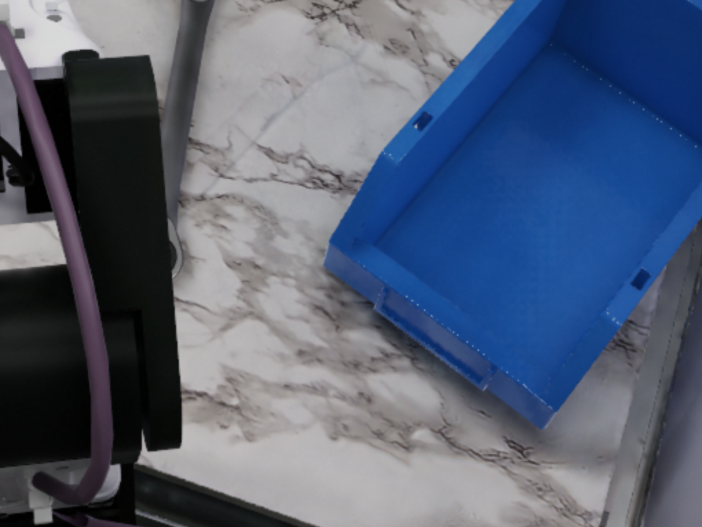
Operator: Is the blue bin near (432, 234) at a shallower depth than the point at (146, 300)? (yes/no)
Robot: no
Operator: How far do you reckon the ratchet wrench near (185, 85) is from the blue bin near (432, 234)? Answer in a sentence.
Robot: The distance of the ratchet wrench near (185, 85) from the blue bin near (432, 234) is about 6.8 inches.
Operator: Where along the depth axis is the ratchet wrench near (185, 85), counting from the camera? Answer in a sentence.
Robot: The ratchet wrench near (185, 85) is at a depth of 40.0 inches.
Operator: How far does the point at (22, 474) lie from the point of view of this shot? Answer in a sentence.
Robot: From the look of it, the point at (22, 474) is 23.3 inches from the camera.
Operator: Guess how far the point at (570, 237) is from the lens. Answer in a sentence.
Robot: The camera sees the point at (570, 237) at a depth of 39.9 inches.
Operator: From this vantage point, how far off is the point at (167, 150)? Answer in a sentence.
Robot: The point at (167, 150) has a depth from the camera of 39.2 inches.
